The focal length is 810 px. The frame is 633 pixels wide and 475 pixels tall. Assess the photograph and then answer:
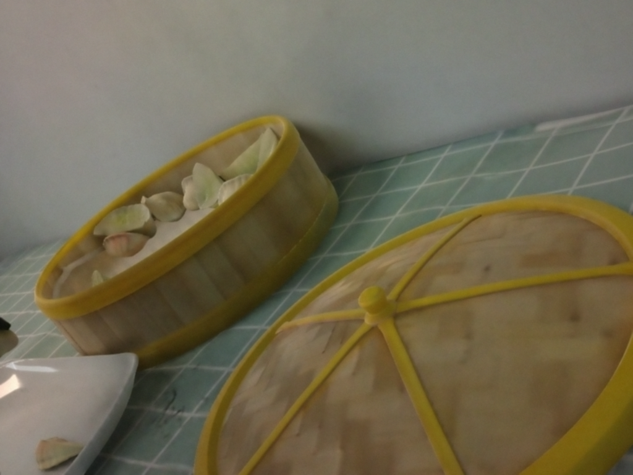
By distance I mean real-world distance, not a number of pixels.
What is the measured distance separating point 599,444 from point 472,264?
0.440 feet

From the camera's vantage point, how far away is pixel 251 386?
0.456 m

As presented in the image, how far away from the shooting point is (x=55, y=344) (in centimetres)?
76.1

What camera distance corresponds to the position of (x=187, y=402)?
20.58 inches

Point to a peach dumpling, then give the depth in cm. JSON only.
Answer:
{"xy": [117, 244], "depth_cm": 75.1}

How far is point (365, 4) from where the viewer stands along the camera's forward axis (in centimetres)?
61.5

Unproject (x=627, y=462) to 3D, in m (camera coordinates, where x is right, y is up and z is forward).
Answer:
(0.114, -0.083, 0.298)

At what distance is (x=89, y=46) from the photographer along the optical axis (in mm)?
820

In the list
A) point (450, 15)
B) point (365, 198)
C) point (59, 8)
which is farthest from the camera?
point (59, 8)

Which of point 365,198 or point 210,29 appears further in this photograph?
point 210,29

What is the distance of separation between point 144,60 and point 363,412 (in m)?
0.531

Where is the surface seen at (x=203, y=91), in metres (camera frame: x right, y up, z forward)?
(-0.108, 0.139, 0.774)

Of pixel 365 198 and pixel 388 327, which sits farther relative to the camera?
pixel 365 198

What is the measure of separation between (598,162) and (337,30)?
0.247 m

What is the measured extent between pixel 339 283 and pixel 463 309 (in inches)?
5.40

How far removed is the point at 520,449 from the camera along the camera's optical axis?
310 mm

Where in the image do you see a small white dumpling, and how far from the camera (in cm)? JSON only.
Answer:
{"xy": [164, 208], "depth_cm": 77.4}

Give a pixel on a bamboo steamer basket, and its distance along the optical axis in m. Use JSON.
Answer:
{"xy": [210, 261], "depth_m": 0.574}

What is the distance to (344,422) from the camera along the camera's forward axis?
1.193ft

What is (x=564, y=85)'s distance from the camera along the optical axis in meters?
0.571
